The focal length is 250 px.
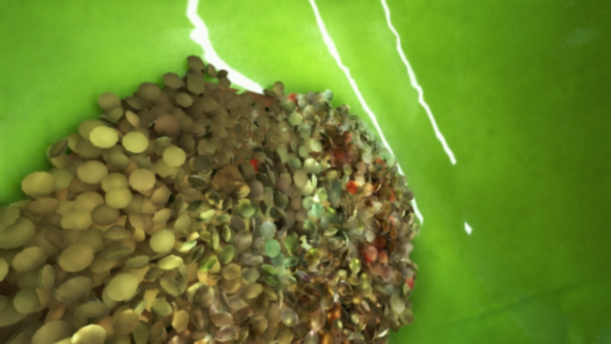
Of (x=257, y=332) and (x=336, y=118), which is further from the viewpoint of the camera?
(x=336, y=118)

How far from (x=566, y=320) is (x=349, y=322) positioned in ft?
0.219

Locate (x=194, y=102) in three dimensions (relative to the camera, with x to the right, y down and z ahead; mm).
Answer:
(-29, -18, 67)

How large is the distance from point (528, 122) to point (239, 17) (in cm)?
10.3

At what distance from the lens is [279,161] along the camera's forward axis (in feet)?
0.252

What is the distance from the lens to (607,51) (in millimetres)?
74

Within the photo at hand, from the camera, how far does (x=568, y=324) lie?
76 mm

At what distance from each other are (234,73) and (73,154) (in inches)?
1.81

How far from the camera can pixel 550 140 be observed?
0.087 m

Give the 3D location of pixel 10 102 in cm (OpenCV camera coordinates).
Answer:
(-5.3, -1.2, 4.6)

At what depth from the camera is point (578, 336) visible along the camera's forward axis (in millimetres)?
74

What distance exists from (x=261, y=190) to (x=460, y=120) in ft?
0.268

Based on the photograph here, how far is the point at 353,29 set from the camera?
9.0cm

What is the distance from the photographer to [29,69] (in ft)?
0.155

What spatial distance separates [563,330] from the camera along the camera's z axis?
7.6cm

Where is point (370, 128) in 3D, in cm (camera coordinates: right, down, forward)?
(2.6, -1.8, 10.3)

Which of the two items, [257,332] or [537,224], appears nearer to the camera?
[257,332]

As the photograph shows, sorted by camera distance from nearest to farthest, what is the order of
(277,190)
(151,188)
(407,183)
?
(151,188)
(277,190)
(407,183)

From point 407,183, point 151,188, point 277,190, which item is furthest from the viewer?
point 407,183

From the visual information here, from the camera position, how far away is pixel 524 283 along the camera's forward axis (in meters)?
0.085

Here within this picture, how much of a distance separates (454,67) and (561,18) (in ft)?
0.095

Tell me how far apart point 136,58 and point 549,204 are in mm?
133
